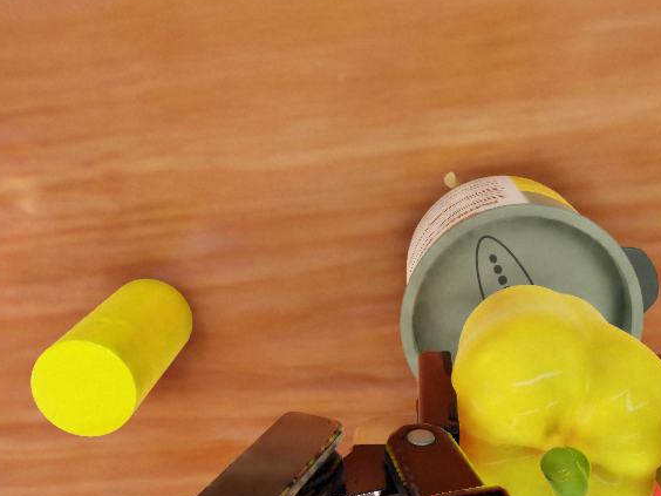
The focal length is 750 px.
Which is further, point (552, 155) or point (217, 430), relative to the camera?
point (217, 430)

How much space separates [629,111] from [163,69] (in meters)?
0.149

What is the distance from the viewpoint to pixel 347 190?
252 mm

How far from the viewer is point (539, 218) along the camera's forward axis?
0.198 meters

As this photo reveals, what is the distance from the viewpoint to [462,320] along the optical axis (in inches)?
8.18

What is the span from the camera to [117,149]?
25.7cm

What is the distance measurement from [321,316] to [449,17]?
0.107 m

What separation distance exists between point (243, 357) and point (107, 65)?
0.106m

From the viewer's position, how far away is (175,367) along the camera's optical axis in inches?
10.82

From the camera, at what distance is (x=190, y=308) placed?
0.268 meters

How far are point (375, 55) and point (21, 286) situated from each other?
146mm

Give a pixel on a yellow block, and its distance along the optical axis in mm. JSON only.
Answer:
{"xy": [110, 358], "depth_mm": 211}

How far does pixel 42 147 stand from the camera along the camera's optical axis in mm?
259

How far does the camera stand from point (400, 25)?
237mm

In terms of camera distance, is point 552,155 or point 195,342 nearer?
point 552,155

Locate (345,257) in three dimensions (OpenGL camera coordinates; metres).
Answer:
(0.005, -0.003, -0.258)

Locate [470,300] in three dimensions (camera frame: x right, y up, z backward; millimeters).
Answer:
(39, -15, -206)
